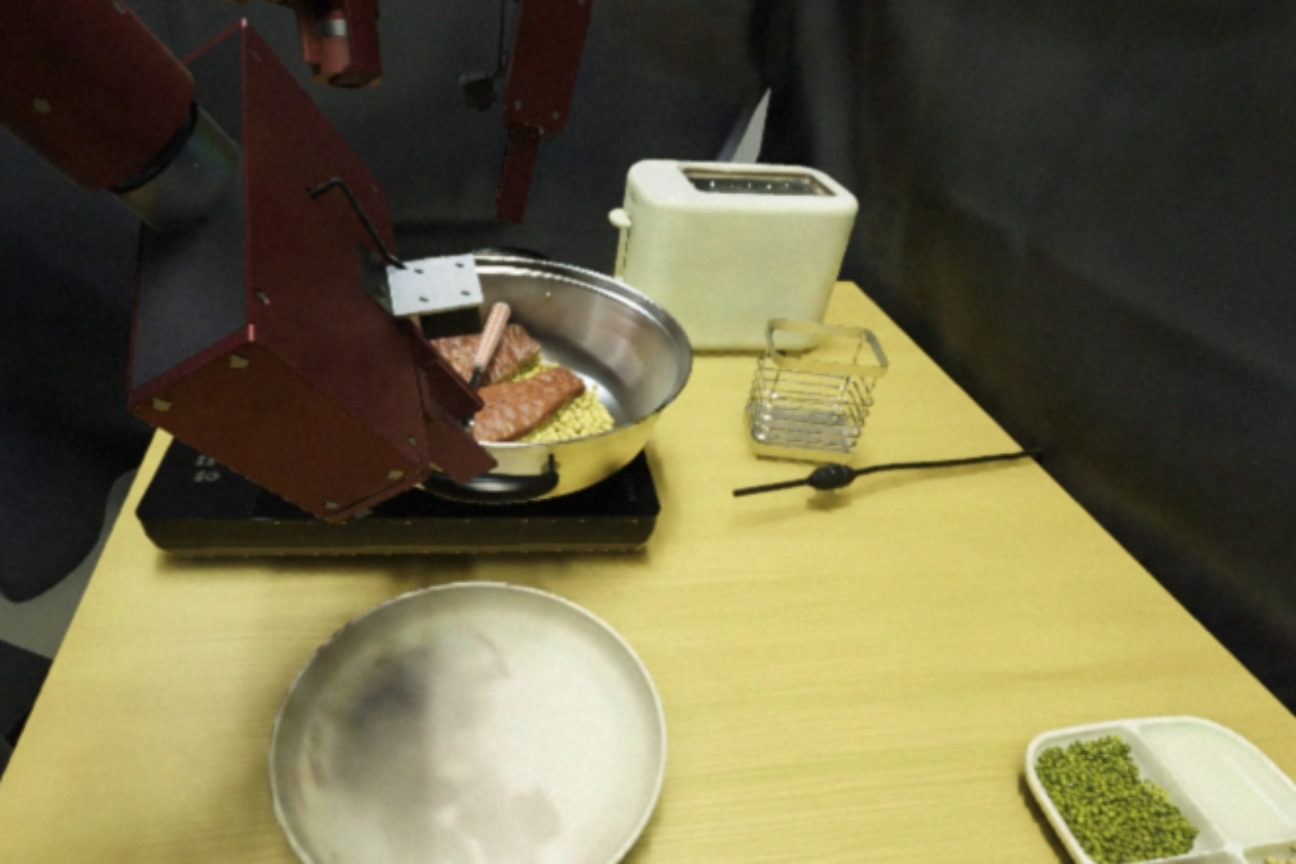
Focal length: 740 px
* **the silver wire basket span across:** 108 mm
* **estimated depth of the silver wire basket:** 705 mm
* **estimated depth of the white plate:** 446 mm
